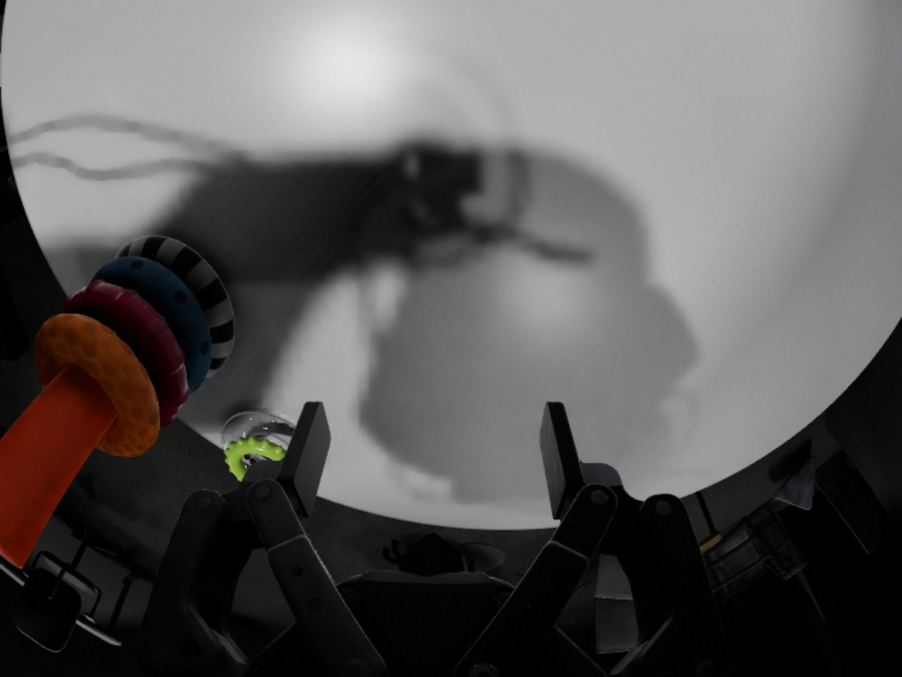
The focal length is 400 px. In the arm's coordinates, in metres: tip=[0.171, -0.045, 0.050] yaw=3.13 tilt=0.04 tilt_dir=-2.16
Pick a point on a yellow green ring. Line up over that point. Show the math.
Yellow green ring: at (241, 450)
Where the gripper would land: (436, 296)
Error right in the picture ≈ -0.143 m
Error up in the picture ≈ -0.101 m
Picture right, in the arm's axes = (cos(yaw), sin(yaw)) = (cos(3.13), sin(3.13)) = (-1.000, 0.012)
Picture up, in the arm's axes = (-sin(yaw), cos(yaw)) = (-0.012, -1.000)
Move = error right * picture right + error up * picture up = -0.143 * (-1.000, 0.012) + (-0.101) * (-0.012, -1.000) = (0.144, 0.099) m
Target = tip + move = (0.171, -0.045) + (0.144, 0.099) = (0.315, 0.054) m
Length of the move = sqrt(0.144^2 + 0.099^2) = 0.175 m
Lined up before moving (within 0.02 m)? 0.175 >= 0.02, so no
